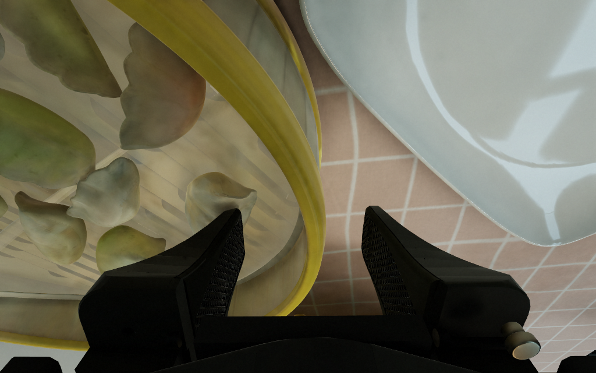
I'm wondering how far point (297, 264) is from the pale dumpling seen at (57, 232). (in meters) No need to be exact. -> 0.12 m
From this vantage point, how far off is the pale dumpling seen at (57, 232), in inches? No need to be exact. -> I'd estimate 6 in.
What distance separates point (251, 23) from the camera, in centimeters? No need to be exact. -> The camera is 10 cm from point (251, 23).
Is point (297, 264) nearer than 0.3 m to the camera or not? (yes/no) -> Yes.
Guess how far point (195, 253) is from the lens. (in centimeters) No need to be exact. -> Roughly 10 cm from the viewpoint.
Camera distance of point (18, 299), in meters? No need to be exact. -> Maybe 0.22 m.
